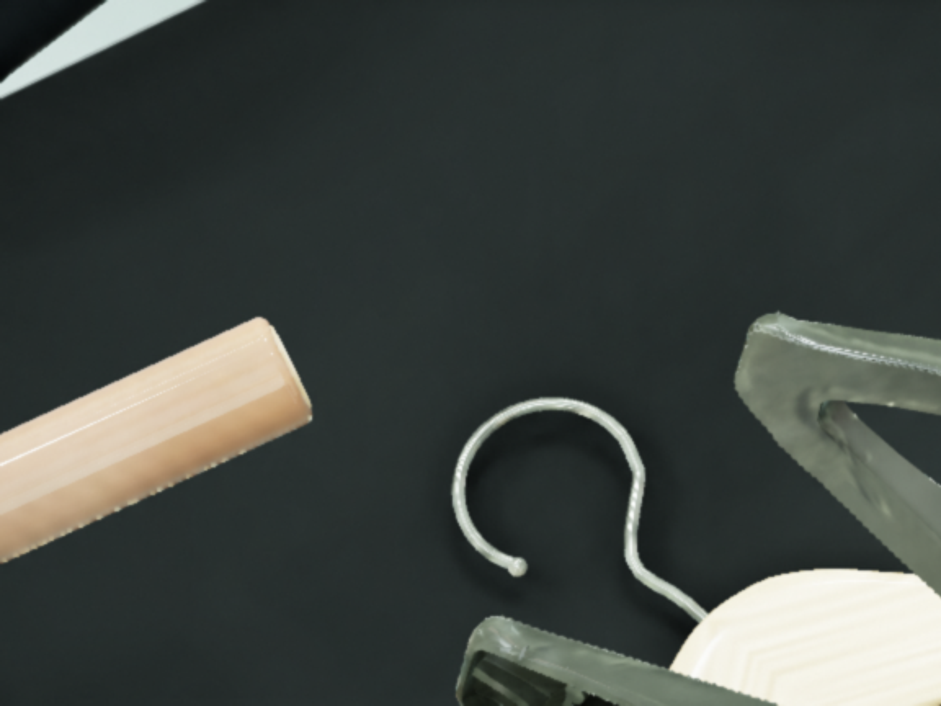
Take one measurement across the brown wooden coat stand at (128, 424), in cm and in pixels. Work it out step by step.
Physical size ≈ 1.7 cm
Endpoints: (110, 384), (159, 491)
Size in pixels = √((159 - 110)² + (491 - 384)²) = 118 px
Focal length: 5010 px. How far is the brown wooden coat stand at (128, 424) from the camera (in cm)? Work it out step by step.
Distance from the camera = focal length · physical size / size in pixels = 5010 · 1.7 / 118 = 72.2 cm
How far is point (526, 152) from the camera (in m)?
1.337
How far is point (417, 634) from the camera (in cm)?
127.8
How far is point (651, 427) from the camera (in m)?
1.297
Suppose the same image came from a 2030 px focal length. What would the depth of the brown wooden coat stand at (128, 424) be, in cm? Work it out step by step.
Distance from the camera = focal length · physical size / size in pixels = 2030 · 1.7 / 118 = 29.2 cm
